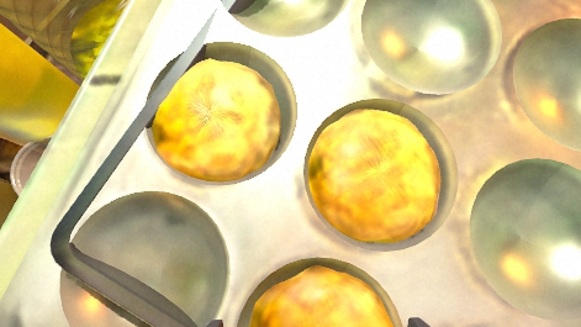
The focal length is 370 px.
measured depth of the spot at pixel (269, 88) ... 16 centimetres
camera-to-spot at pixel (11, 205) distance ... 27 centimetres
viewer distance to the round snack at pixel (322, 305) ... 14 centimetres
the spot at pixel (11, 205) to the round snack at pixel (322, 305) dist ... 25 centimetres
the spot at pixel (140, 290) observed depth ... 15 centimetres
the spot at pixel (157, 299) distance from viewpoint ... 15 centimetres
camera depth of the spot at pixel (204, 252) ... 16 centimetres
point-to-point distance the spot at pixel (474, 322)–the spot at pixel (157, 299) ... 12 centimetres
